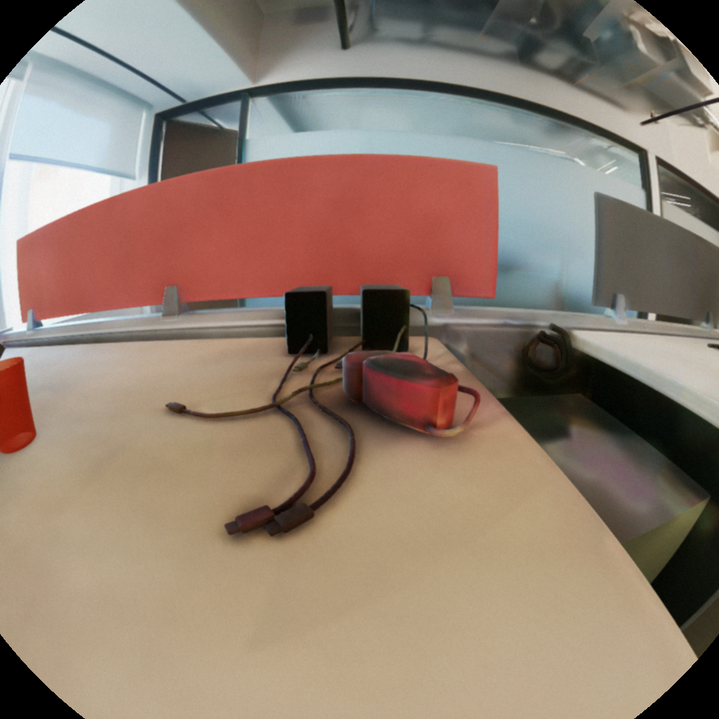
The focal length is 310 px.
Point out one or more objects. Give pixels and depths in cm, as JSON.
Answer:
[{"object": "dark brown charging cable", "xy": [286, 525], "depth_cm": 14.7}, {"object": "dark reddish-brown cable", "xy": [262, 518], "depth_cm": 15.0}]

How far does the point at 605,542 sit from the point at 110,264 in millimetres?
983

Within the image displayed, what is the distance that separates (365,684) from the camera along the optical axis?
2.72 inches

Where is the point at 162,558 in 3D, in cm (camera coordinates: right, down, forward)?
(-10.3, 10.4, 11.7)

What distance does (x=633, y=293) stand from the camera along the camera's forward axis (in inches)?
24.48

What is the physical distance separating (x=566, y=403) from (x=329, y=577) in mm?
656

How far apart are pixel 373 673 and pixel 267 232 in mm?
674

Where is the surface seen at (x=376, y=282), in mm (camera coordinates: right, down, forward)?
(35, -157, 625)

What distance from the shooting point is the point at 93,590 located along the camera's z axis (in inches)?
3.25

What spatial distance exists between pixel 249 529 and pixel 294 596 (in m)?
0.049

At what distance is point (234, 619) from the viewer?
9.3cm

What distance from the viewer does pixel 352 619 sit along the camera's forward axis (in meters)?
0.099

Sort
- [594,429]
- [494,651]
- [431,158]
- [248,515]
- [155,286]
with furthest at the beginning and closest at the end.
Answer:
[155,286] > [431,158] > [594,429] > [248,515] > [494,651]

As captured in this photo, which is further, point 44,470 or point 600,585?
point 44,470

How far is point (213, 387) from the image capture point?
0.346 metres

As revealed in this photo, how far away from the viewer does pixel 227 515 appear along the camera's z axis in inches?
6.18

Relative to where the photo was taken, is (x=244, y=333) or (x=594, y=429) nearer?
(x=594, y=429)

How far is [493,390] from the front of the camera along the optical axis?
65.5cm
